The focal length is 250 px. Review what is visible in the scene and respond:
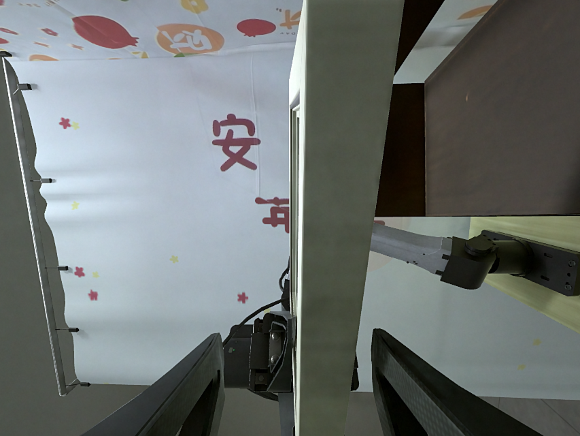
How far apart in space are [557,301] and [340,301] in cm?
58.4

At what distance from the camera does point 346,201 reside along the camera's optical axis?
2.53 inches

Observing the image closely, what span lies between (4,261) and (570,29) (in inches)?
81.00

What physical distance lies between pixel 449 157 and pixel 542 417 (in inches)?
68.65

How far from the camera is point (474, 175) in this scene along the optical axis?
26.2cm

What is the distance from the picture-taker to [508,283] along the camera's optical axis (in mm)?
529

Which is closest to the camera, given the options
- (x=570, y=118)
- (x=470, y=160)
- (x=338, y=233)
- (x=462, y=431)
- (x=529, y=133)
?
(x=462, y=431)

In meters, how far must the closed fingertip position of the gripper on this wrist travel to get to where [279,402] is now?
0.189

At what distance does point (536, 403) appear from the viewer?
4.102 feet

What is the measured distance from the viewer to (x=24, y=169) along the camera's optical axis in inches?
28.43

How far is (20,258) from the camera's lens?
1358mm

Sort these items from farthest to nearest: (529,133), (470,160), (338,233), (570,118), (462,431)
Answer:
(470,160)
(529,133)
(570,118)
(338,233)
(462,431)

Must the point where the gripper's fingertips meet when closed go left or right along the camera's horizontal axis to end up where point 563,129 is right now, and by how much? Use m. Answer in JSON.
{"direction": "right", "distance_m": 0.191}

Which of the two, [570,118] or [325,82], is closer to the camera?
[325,82]

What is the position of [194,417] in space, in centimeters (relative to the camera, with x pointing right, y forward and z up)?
(-3.0, 7.6, -6.2)

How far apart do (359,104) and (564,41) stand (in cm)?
23.4

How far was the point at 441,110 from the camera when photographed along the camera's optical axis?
32.2cm

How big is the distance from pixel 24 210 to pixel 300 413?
1.979 m

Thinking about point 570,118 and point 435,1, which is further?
point 435,1

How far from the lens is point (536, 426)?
1.251 metres

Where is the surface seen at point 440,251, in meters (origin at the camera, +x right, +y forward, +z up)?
(0.275, 0.451, -0.062)

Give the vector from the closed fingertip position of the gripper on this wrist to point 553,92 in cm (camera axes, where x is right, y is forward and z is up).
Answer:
(19.1, 8.9, 14.0)

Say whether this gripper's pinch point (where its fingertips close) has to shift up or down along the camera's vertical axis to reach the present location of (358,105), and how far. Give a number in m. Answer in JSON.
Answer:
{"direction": "up", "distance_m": 0.074}

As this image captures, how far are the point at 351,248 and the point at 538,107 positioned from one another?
0.234 m

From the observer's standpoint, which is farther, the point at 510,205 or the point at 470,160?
the point at 470,160

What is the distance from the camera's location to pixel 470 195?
269 mm

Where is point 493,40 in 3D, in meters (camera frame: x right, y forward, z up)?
(0.195, 0.236, 0.169)
